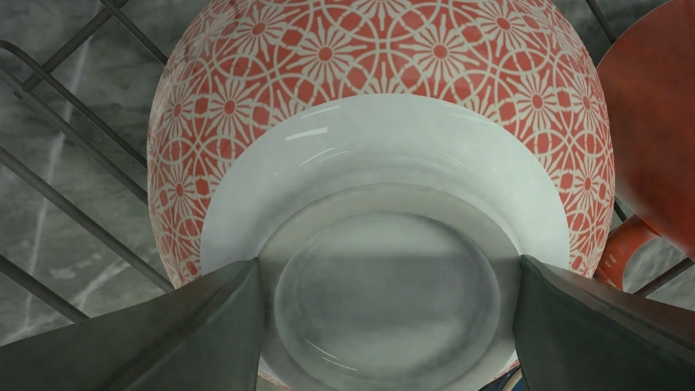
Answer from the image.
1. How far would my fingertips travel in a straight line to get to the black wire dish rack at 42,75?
14.4 centimeters
